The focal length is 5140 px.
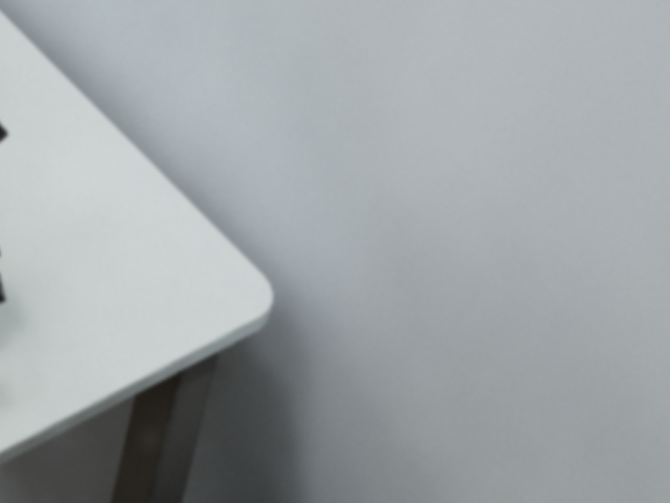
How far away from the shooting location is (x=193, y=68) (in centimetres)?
428.5

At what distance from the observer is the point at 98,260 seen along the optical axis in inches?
167.43

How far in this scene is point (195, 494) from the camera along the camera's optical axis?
14.921ft

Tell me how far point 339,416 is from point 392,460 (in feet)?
0.221

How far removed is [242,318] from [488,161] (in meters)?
0.320

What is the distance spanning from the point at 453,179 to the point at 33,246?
0.393 m

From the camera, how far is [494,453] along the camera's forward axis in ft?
13.670

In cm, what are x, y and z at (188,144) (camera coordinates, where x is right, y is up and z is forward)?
(-12.3, 9.0, 433.5)

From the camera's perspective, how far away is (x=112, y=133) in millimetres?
4356

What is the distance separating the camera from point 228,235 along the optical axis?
4343 mm

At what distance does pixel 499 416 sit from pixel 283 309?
0.266 m

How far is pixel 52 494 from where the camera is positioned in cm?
474.2

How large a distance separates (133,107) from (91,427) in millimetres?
387

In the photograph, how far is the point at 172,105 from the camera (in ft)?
14.209

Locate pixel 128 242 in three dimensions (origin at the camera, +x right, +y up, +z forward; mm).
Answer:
(-171, 8, 4273)

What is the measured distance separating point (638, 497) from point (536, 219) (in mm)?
237

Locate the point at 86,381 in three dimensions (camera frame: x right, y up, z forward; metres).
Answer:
(-0.200, -0.105, 4.160)

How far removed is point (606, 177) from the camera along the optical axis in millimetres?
3909
